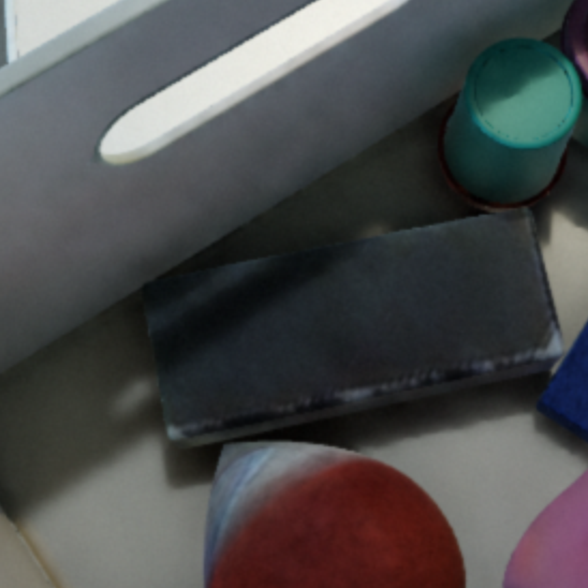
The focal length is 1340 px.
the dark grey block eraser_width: 0.05 meters.
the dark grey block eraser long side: 0.12 meters.
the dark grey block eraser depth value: 0.41 meters.
